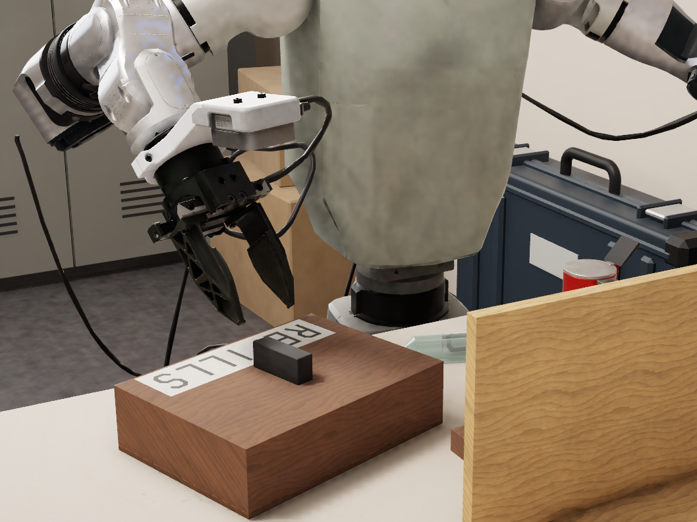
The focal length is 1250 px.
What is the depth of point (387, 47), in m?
1.033
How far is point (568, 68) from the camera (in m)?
2.487
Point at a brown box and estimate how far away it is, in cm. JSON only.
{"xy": [364, 399], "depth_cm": 81.6}
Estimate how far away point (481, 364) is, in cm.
67.8
